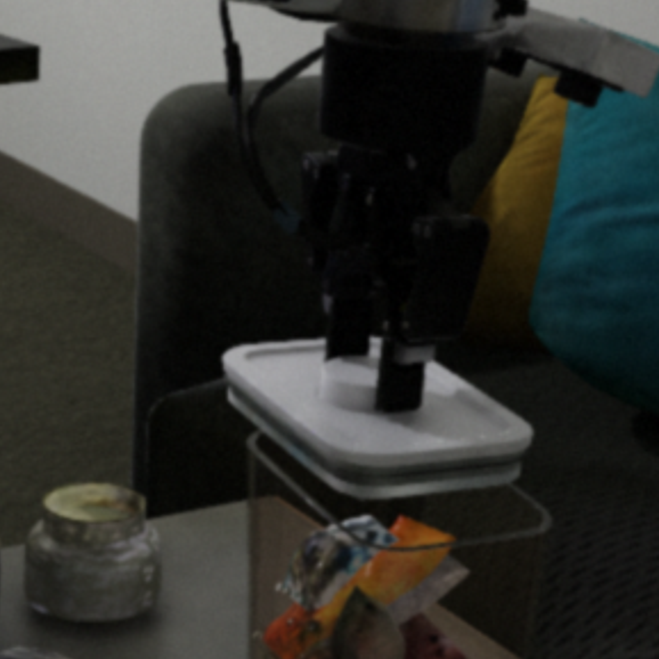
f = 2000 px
Estimate the extra distance from the camera to the candle jar located at (80,566) compared with the white lid located at (375,452). Use m. Just the number. 0.22
Which is the closer of the two, the spot at pixel (121,609) or the spot at pixel (527,379)? spot at pixel (121,609)
Of the spot at pixel (552,402) and the spot at pixel (277,44), which is a longer way from the camera? spot at pixel (277,44)
What's the camera depth reading for the spot at pixel (523,181)? Use m. Just the number. 1.71
How far from the white lid located at (375,452) is the candle jar located at (80,566)? Use m. Just the number. 0.29
the spot at pixel (222,450) further than 1.1 m from cam Yep
